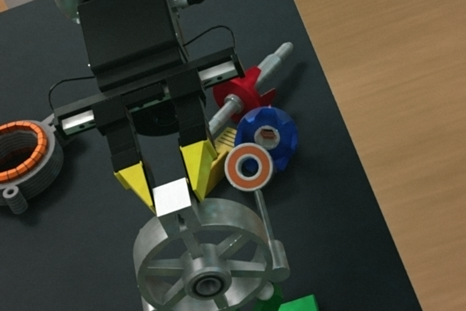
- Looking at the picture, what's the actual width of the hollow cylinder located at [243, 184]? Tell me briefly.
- roughly 1.8 inches
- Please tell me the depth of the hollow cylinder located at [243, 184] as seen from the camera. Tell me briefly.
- Somewhere near 44.9 inches.
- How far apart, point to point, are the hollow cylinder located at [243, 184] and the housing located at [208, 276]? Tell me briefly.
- 11.2 inches or so.
